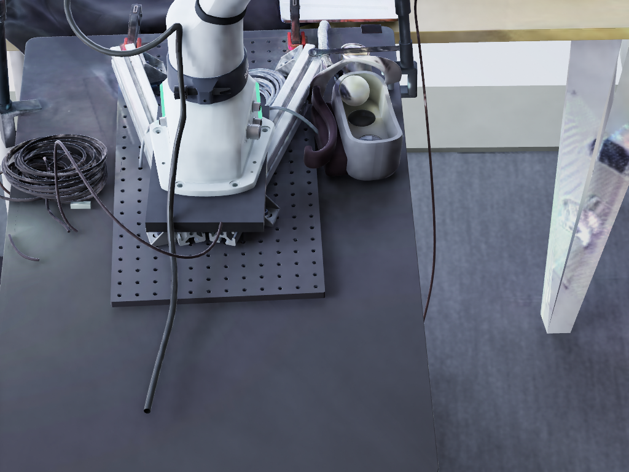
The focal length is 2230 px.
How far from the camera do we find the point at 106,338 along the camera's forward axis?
3.123 metres

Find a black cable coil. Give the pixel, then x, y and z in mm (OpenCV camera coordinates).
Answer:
(29, 145), at (-432, -137, 3384)

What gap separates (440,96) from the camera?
15.353 ft

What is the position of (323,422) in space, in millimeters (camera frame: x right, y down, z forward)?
(12, 250, 2994)

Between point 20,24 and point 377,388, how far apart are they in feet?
3.424

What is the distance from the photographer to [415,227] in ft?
14.428

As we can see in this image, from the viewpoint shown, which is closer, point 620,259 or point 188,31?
point 188,31

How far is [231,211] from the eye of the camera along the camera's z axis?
322.6cm

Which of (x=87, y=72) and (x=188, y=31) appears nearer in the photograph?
(x=188, y=31)

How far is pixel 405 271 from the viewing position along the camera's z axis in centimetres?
321.5

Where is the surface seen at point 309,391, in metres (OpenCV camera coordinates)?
(-0.006, 0.211, 3.038)

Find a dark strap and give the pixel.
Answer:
(321, 51)

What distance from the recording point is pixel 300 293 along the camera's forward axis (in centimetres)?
316.8

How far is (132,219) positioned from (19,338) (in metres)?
0.279

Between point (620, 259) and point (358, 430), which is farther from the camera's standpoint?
point (620, 259)

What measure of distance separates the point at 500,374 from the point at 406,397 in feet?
3.589

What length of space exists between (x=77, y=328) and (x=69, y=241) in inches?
7.31

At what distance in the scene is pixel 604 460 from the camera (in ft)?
12.917

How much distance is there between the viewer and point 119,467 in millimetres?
2940
